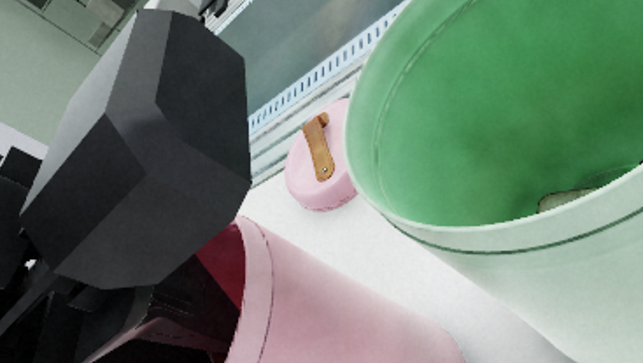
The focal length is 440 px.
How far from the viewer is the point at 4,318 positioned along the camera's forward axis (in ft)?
0.374

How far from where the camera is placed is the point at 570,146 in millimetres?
215

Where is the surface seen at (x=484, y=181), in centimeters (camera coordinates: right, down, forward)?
(7.7, 0.1, 20.8)

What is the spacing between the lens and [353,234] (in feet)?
1.143

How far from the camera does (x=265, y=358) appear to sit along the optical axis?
0.136 meters

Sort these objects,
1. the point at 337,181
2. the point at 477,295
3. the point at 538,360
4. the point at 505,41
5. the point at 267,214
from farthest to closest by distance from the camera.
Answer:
the point at 267,214 → the point at 337,181 → the point at 477,295 → the point at 538,360 → the point at 505,41

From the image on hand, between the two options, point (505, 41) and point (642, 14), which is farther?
point (505, 41)

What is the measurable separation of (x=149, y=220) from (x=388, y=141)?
101 millimetres

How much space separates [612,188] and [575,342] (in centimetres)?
10.4

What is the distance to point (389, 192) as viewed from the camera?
0.145 meters

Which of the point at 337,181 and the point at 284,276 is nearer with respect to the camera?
the point at 284,276

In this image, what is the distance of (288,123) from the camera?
508 millimetres

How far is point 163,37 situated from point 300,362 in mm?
108

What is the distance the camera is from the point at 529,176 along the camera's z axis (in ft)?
0.734

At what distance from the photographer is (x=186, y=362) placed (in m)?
0.173

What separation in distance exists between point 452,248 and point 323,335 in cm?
7.1

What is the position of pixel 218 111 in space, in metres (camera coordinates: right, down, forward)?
(-0.022, -0.014, 0.092)
